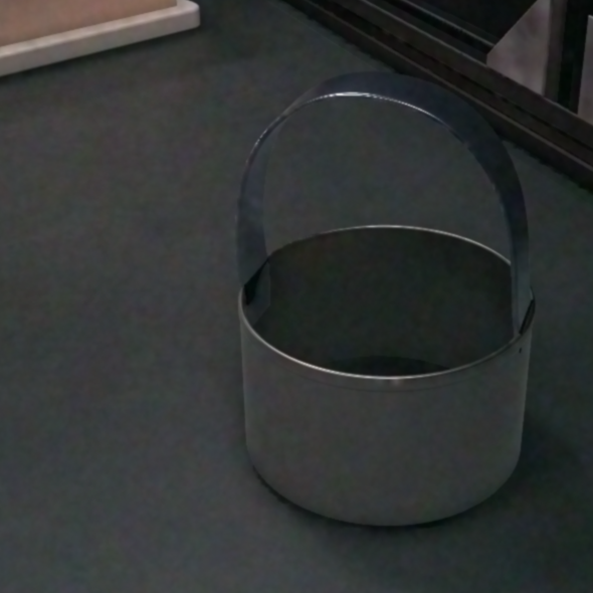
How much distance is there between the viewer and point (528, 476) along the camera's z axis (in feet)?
0.721

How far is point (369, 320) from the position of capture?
248 mm

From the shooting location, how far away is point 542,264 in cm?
29.1

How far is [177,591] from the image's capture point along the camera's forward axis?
7.70 inches

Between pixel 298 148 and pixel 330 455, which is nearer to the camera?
pixel 330 455

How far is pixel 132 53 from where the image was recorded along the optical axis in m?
0.440

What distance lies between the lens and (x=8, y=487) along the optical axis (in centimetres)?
22.0

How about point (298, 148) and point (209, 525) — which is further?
point (298, 148)

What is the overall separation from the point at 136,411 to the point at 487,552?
0.264 ft

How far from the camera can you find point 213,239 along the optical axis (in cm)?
30.6

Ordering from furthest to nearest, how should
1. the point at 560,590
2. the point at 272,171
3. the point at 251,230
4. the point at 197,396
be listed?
the point at 272,171 → the point at 197,396 → the point at 251,230 → the point at 560,590

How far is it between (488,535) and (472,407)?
0.026 metres

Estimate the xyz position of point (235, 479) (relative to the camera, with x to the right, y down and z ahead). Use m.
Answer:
(-0.012, 0.036, 0.221)

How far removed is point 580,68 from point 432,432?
0.159 meters

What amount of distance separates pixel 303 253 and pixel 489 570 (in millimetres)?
74

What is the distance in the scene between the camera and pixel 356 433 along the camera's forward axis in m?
0.196

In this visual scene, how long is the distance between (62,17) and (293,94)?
4.01 inches

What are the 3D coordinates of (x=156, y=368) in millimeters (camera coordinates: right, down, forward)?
(-32, 16, 254)

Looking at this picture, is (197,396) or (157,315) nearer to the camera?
(197,396)

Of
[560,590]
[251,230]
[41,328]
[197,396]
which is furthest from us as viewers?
[41,328]

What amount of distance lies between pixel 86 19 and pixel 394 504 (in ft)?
0.962

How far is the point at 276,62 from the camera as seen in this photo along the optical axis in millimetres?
427

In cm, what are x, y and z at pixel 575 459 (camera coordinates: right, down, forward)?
(5.5, 3.2, 22.4)
